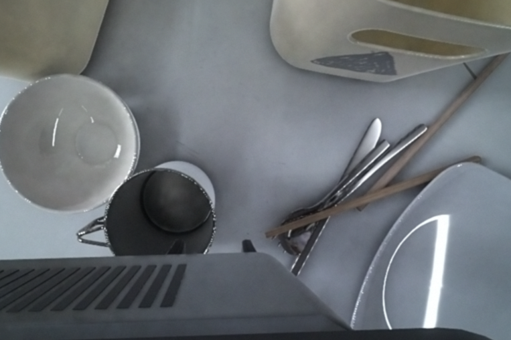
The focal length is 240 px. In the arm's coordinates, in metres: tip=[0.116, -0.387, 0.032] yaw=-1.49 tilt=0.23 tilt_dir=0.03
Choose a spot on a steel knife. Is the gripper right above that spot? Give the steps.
Steel knife: pixel (366, 145)
Where the gripper would land: (214, 236)
Error right in the image ≈ 0.158 m
Error up in the image ≈ 0.064 m
Image right, in the arm's axes = (cos(yaw), sin(yaw)) = (cos(-1.49), sin(-1.49)) = (0.081, -0.997)
Image up, in the arm's axes = (-sin(yaw), cos(yaw)) = (0.997, 0.081)
Move = error right · image right + error up · image up = 0.158 · (0.081, -0.997) + 0.064 · (0.997, 0.081) = (0.077, -0.152) m
Target = tip + move = (0.116, -0.387) + (0.077, -0.152) = (0.193, -0.539) m
Length of the move = √(0.077² + (-0.152)²) = 0.170 m
Lined up (within 0.02 m)? 0.170 ≥ 0.02, so no
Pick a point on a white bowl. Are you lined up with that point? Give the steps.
White bowl: pixel (92, 152)
Where the gripper would land: (214, 236)
Error right in the image ≈ -0.126 m
Error up in the image ≈ 0.058 m
Image right, in the arm's axes = (cos(yaw), sin(yaw)) = (cos(-1.49), sin(-1.49)) = (0.081, -0.997)
Image up, in the arm's axes = (-sin(yaw), cos(yaw)) = (0.997, 0.081)
Move = error right · image right + error up · image up = -0.126 · (0.081, -0.997) + 0.058 · (0.997, 0.081) = (0.048, 0.130) m
Target = tip + move = (0.116, -0.387) + (0.048, 0.130) = (0.164, -0.257) m
Length of the move = √(0.048² + 0.130²) = 0.139 m
Lined up (within 0.02 m)? 0.139 ≥ 0.02, so no
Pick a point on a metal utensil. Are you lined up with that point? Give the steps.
Metal utensil: pixel (293, 215)
Where the gripper would land: (214, 236)
Error right in the image ≈ 0.081 m
Error up in the image ≈ -0.010 m, ignoring height (the point only appears above the landing spot because of the viewpoint)
Image right, in the arm's axes = (cos(yaw), sin(yaw)) = (cos(-1.49), sin(-1.49)) = (0.081, -0.997)
Image up, in the arm's axes = (-sin(yaw), cos(yaw)) = (0.997, 0.081)
Move = error right · image right + error up · image up = 0.081 · (0.081, -0.997) + (-0.010) · (0.997, 0.081) = (-0.003, -0.082) m
Target = tip + move = (0.116, -0.387) + (-0.003, -0.082) = (0.113, -0.469) m
Length of the move = √((-0.003)² + (-0.082)²) = 0.082 m
Lined up (within 0.02 m)? 0.082 ≥ 0.02, so no
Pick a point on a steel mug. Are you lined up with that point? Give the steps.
Steel mug: pixel (134, 219)
Where the gripper would land: (214, 236)
Error right in the image ≈ -0.077 m
Error up in the image ≈ -0.004 m
Image right, in the arm's axes = (cos(yaw), sin(yaw)) = (cos(-1.49), sin(-1.49)) = (0.081, -0.997)
Image up, in the arm's axes = (-sin(yaw), cos(yaw)) = (0.997, 0.081)
Move = error right · image right + error up · image up = -0.077 · (0.081, -0.997) + (-0.004) · (0.997, 0.081) = (-0.010, 0.076) m
Target = tip + move = (0.116, -0.387) + (-0.010, 0.076) = (0.106, -0.311) m
Length of the move = √((-0.010)² + 0.076²) = 0.077 m
Lined up (within 0.02 m)? 0.077 ≥ 0.02, so no
